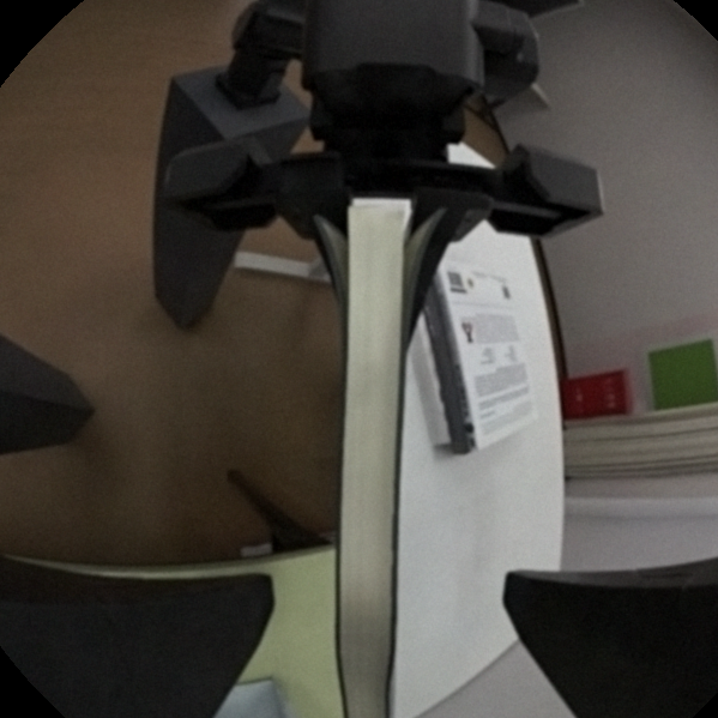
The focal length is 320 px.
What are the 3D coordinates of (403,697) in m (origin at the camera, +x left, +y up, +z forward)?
(-0.056, -0.509, 0.293)

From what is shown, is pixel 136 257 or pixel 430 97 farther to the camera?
pixel 136 257

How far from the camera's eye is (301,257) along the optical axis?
3.842ft

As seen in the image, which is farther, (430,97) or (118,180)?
(118,180)

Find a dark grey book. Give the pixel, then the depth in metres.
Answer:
[368, 539], 0.065 metres

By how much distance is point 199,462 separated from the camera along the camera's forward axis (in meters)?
0.850

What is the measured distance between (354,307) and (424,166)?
0.075 m

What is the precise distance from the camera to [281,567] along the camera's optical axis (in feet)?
0.849

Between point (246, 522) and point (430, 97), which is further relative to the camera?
point (246, 522)

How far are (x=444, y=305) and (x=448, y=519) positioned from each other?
293 mm

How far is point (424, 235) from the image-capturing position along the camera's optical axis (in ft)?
0.267

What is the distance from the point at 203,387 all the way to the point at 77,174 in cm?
94.0

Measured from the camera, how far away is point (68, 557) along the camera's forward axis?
0.543 metres

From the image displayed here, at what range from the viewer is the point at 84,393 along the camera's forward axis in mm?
693

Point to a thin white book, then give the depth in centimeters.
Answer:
[436, 411], 40.2 centimeters

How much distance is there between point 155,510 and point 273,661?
0.734m

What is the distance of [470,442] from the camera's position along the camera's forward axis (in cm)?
37.9

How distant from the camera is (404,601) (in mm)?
336

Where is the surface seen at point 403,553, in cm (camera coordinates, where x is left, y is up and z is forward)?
(-5.2, -24.2, 35.1)
